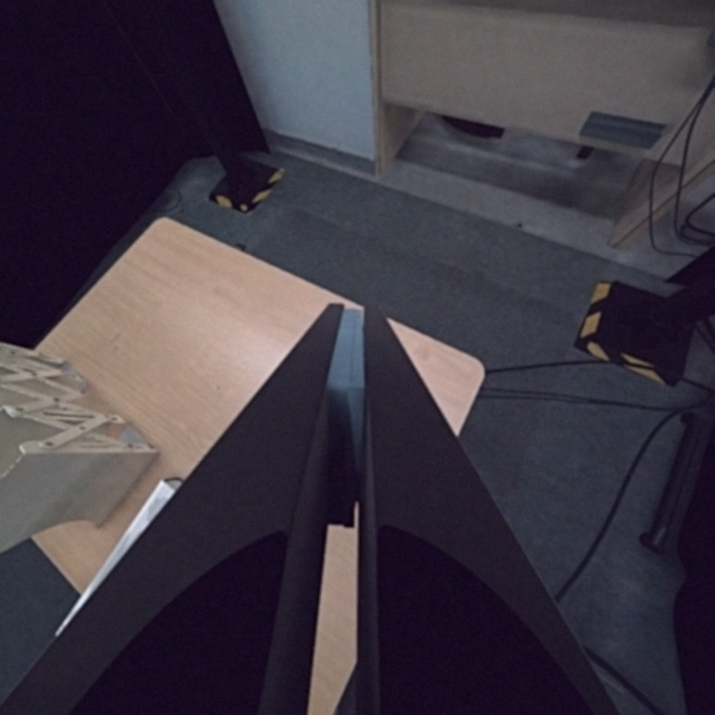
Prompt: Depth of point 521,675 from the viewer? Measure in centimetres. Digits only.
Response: 1.5

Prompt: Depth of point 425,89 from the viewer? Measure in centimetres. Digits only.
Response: 98.4

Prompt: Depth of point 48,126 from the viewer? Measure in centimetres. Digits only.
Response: 102.6

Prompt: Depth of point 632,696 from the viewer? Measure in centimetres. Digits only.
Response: 67.8

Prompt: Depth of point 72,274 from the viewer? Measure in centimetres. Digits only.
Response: 123.4

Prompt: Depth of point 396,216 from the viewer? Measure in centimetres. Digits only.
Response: 128.4

